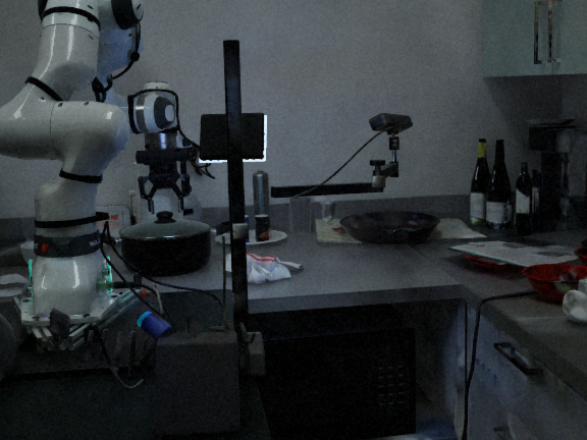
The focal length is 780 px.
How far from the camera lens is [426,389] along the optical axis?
2.228 m

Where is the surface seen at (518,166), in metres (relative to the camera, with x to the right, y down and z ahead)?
(0.780, -0.186, 2.680)

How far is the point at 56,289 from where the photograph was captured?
140.0 cm

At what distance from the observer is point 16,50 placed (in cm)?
241.4

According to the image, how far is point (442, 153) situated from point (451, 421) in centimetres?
98.5

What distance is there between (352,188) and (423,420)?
2.574 feet

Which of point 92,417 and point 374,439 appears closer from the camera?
point 92,417

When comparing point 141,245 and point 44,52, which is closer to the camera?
point 44,52

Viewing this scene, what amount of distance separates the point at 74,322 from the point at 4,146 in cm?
35.2

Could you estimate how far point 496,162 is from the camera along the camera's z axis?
8.206 feet

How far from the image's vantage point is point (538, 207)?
2.482m

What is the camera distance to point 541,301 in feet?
5.575

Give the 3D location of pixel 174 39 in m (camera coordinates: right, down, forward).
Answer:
(-0.375, -0.572, 2.466)

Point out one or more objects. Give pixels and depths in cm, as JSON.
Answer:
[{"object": "coffee maker", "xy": [556, 150], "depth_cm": 240.5}, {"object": "grey box", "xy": [203, 361], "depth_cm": 106.0}, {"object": "dark frying pan", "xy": [381, 223], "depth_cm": 257.4}, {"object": "glass pot lid", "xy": [178, 229], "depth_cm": 205.7}, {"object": "pale yellow rectangle", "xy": [323, 227], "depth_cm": 255.1}]

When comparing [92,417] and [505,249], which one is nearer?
[92,417]

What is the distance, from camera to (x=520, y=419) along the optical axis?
1617 millimetres

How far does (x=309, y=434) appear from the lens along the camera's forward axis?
194.1cm

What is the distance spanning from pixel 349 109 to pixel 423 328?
786mm
